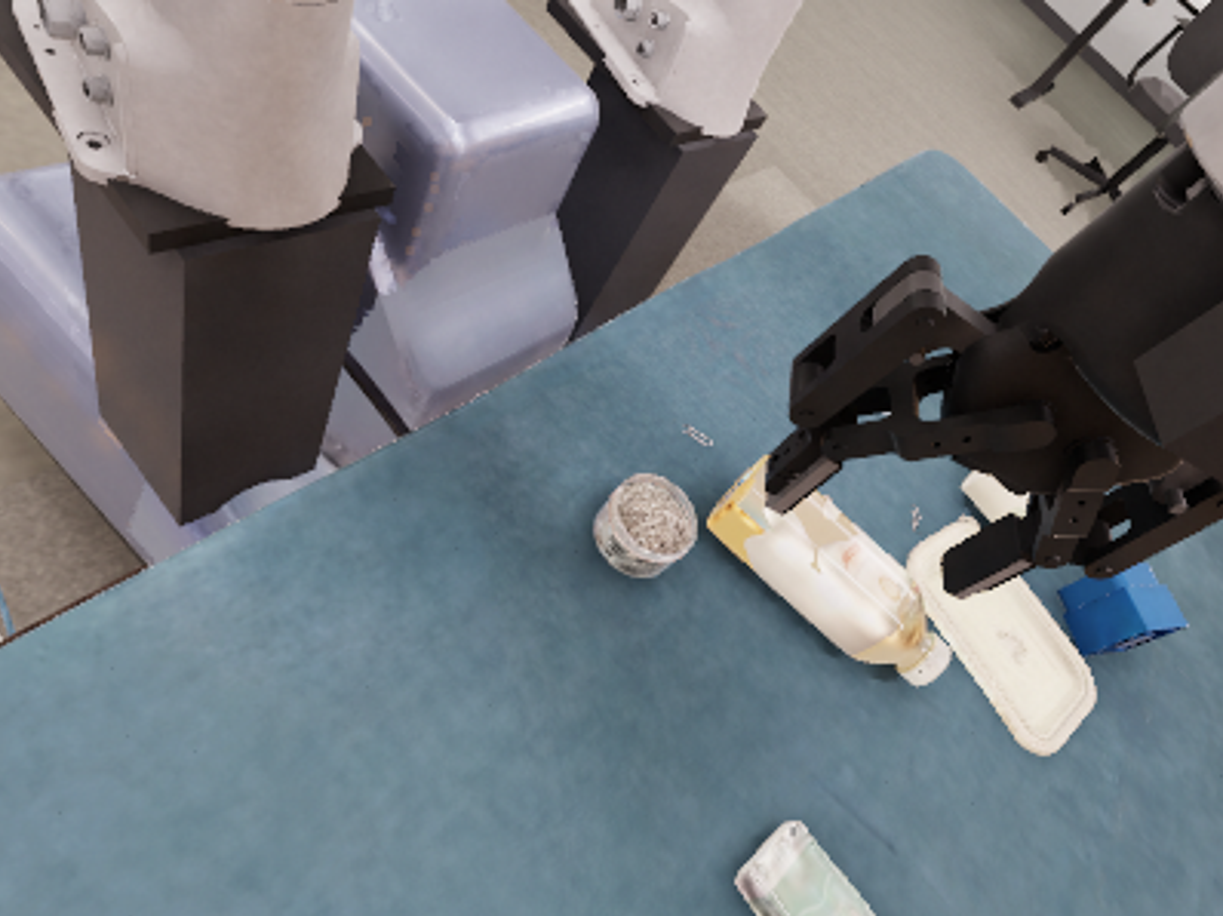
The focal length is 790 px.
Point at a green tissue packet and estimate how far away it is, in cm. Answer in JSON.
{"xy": [791, 883], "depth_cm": 42.7}
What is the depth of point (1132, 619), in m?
0.641
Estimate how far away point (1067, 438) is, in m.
0.244
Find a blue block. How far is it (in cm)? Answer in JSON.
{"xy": [1120, 600], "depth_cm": 65.0}
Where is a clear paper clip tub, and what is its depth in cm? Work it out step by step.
Location: (619, 548)
Edges: (608, 562), (681, 489)
Span in pixels = sqrt((681 - 608)**2 + (562 - 489)**2) = 103 px
Actual span ~ 7.0 cm
Depth = focal length * actual span / span in pixels = 790 * 7.0 / 103 = 53.7 cm
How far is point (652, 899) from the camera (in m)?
0.411
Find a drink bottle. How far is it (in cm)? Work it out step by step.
Location: (865, 628)
Edges: (736, 482), (925, 657)
Span in pixels = sqrt((925 - 736)**2 + (657 - 482)**2) = 258 px
Actual span ~ 17.5 cm
Depth = focal length * actual span / span in pixels = 790 * 17.5 / 258 = 53.6 cm
